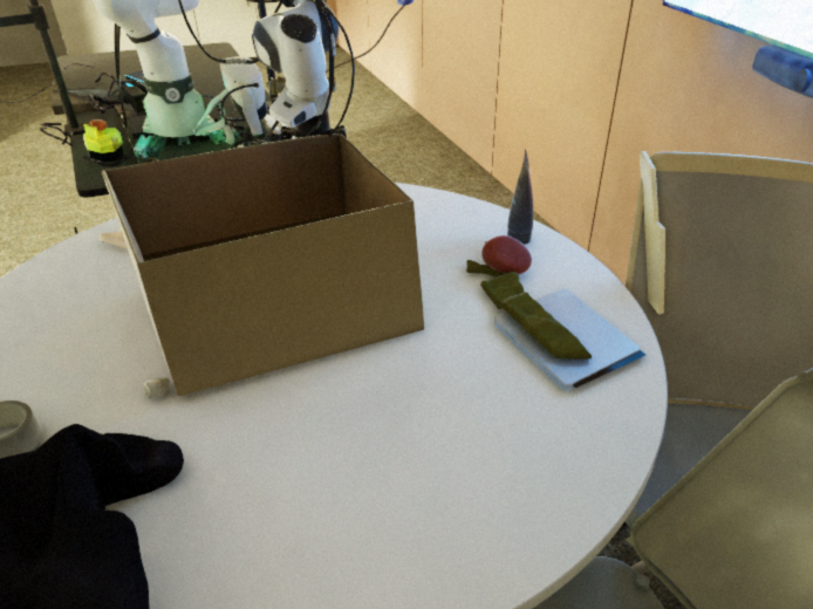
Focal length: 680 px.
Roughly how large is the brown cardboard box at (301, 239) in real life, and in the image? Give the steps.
Physical span ≈ 46.2 cm
Opposite edges: (139, 283), (414, 209)
Apparent span = √((414 - 139)² + (283 - 209)²) = 285 px
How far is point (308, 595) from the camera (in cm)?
89.8
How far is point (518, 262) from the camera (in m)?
1.47
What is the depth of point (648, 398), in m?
1.22
